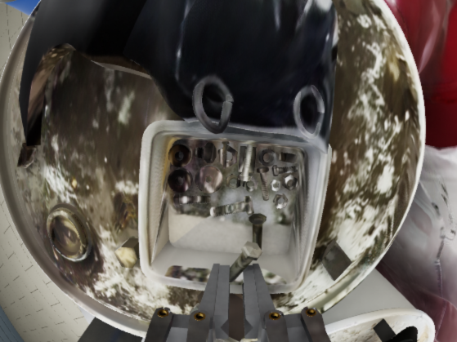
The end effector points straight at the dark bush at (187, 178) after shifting 4.2 cm left and 7.0 cm up.
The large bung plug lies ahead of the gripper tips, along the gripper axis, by 6.5 cm.
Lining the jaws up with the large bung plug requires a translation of 21.7 cm left and 0.2 cm up.
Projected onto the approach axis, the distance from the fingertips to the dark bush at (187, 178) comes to 4.7 cm.
